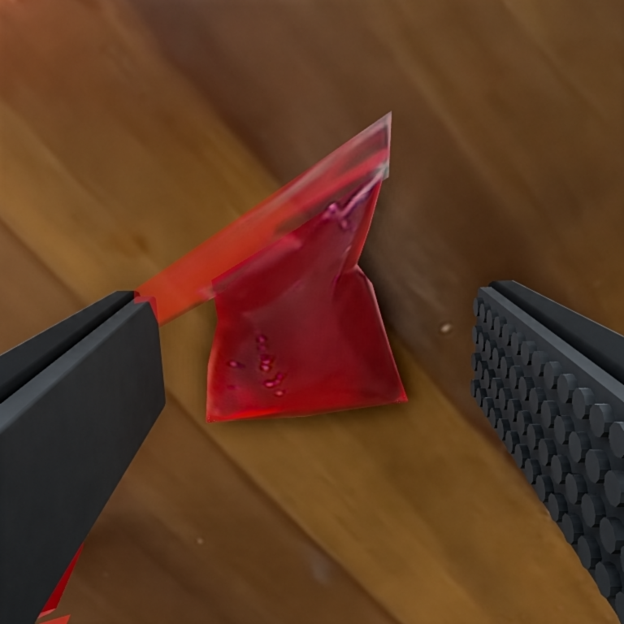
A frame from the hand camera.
1. Compare the depth of point (522, 321) and the red sachet at pixel (291, 286). Which is farther?
the red sachet at pixel (291, 286)
2. Please report the distance between the lens and point (155, 220).
128 millimeters
3. Find the real distance, not the image one, between the red sachet at pixel (291, 286) and point (157, 151).
42 millimeters
4. distance camera point (422, 574)
151 millimeters
5. Find the distance between point (444, 565) and the camera.
150 millimeters
6. How far is point (227, 192) located from point (422, 574)?
104 millimeters
